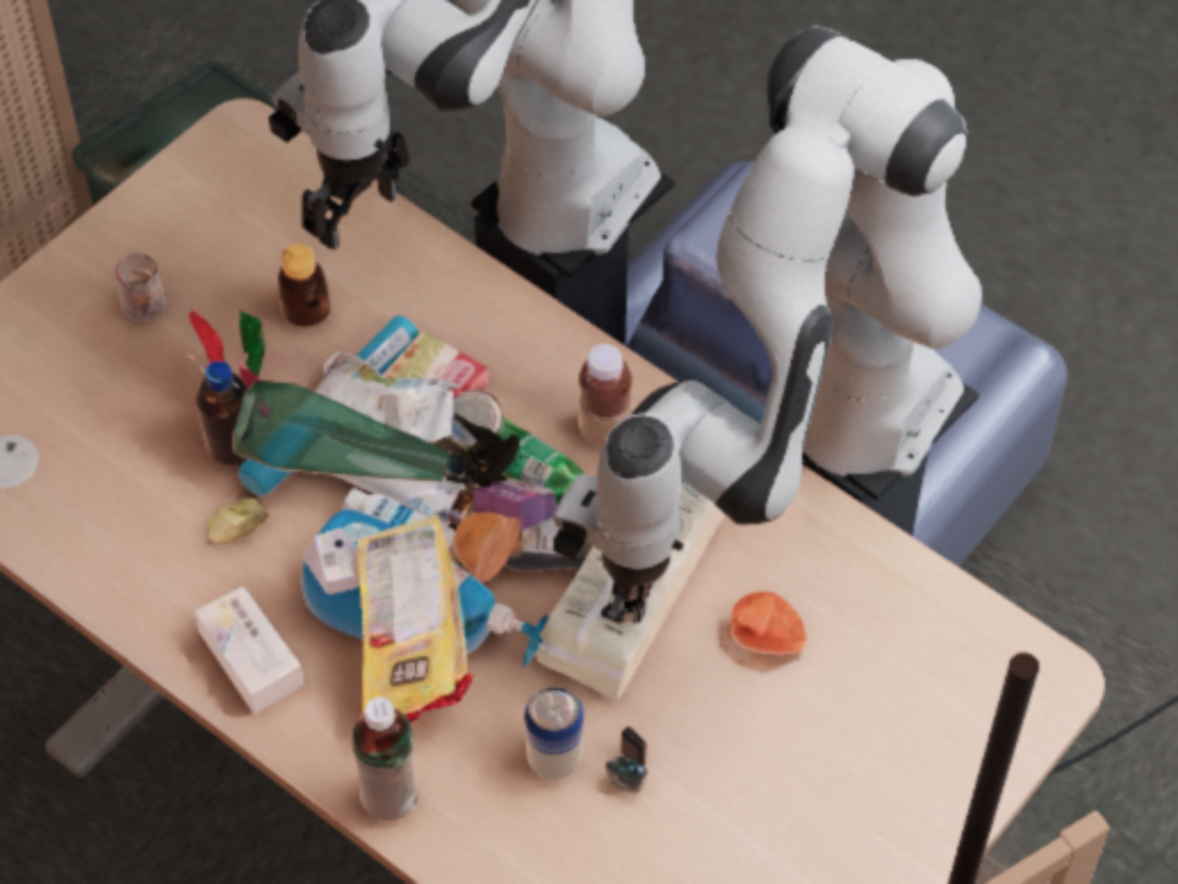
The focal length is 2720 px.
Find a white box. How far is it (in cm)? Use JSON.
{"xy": [247, 655], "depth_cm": 304.3}
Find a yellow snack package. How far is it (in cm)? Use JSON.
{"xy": [415, 639], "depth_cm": 301.3}
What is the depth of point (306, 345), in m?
3.35
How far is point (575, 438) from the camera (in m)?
3.29
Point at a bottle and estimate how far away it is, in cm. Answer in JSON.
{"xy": [390, 787], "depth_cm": 291.9}
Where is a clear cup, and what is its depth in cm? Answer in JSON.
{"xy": [140, 301], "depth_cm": 331.8}
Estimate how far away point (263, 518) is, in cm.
318.5
